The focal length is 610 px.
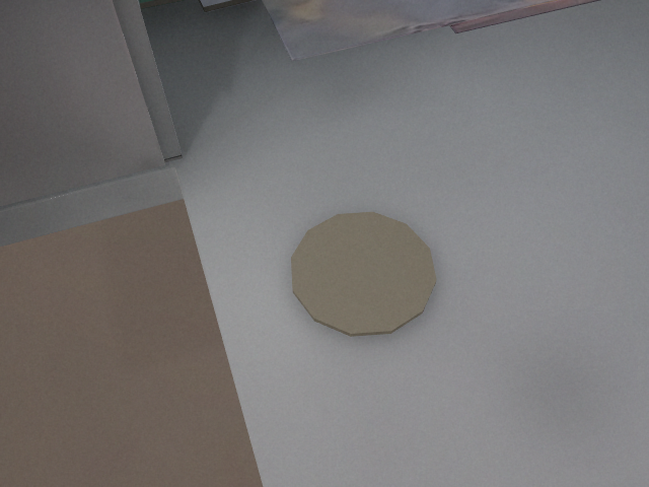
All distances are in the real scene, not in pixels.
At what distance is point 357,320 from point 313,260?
41 millimetres

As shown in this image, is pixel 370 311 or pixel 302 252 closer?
pixel 370 311

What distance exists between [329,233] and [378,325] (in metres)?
0.060

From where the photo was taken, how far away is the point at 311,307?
0.300 m

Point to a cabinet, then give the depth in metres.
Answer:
[131, 8], 0.282 metres

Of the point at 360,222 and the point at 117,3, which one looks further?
the point at 360,222

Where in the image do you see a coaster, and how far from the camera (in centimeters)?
[353,285], 30.7 centimeters

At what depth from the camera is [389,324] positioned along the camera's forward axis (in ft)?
0.964

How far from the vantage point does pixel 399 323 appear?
0.965 ft

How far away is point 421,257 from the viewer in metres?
0.316

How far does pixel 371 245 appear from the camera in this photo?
32.1cm

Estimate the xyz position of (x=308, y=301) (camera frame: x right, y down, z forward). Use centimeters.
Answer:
(-0.8, 2.9, 30.2)

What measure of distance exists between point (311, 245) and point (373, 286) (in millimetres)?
41

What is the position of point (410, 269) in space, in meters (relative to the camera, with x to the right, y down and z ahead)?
(0.044, 0.013, 0.312)

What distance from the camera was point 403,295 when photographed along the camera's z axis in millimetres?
303

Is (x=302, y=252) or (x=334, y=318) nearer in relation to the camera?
(x=334, y=318)

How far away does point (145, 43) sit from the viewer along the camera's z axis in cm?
29.8

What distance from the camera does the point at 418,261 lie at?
0.315 meters

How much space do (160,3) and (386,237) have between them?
0.262 meters
